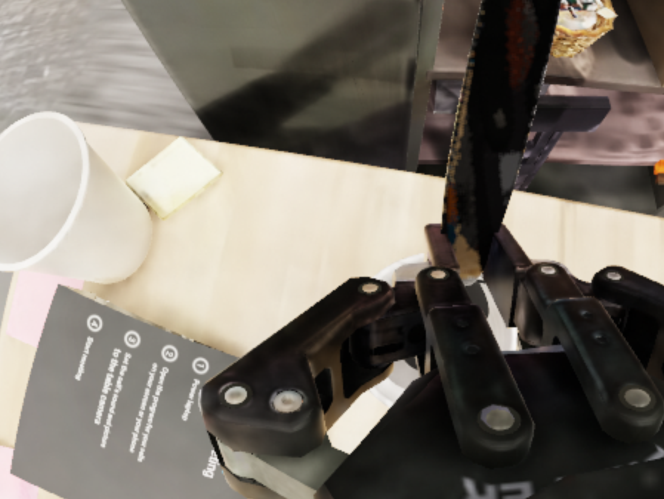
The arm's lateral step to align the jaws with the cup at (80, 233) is 7.9 inches left.
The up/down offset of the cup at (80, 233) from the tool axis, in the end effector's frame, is 0.9 inches down.
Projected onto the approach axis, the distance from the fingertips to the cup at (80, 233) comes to 2.5 inches.
